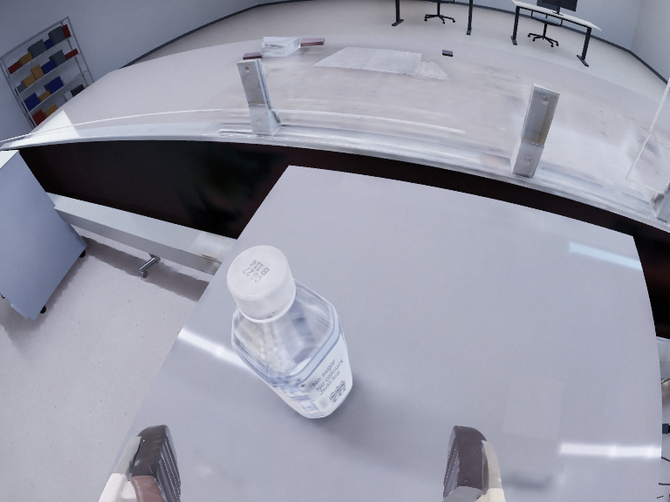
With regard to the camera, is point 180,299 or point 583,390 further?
point 180,299

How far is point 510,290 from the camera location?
1.091 ft

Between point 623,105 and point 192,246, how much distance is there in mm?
1914

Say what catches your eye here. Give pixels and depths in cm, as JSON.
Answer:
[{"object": "clear plastic bottle", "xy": [315, 355], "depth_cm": 16.7}]

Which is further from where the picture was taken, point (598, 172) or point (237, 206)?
point (237, 206)

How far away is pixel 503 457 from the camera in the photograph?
0.22 m

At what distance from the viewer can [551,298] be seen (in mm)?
318

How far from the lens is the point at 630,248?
0.34 meters

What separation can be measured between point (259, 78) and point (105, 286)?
1596 millimetres

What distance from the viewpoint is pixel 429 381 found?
282 mm

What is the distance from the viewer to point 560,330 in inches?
11.46

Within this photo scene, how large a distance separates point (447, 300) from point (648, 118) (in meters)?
1.56

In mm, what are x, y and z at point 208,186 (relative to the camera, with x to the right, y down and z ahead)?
(-410, -210, 962)

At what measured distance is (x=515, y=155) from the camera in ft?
1.82

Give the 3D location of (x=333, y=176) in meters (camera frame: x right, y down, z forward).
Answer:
(-0.002, -0.116, 0.489)

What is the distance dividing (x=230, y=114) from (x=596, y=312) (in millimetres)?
1071

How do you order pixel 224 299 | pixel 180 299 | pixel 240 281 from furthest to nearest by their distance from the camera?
pixel 180 299 → pixel 224 299 → pixel 240 281

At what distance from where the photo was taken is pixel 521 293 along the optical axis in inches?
12.92
